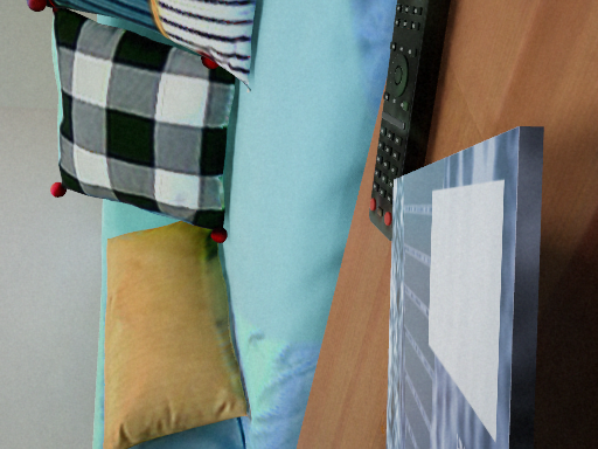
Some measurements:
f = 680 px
[INFO] point-to-point distance the surface at (348,110)–the yellow pillow at pixel (190,381): 60.8 cm
[INFO] depth of the surface at (348,110): 71.5 cm
[INFO] direct distance the magazine at pixel (454,351)–the surface at (105,273): 142.5 cm
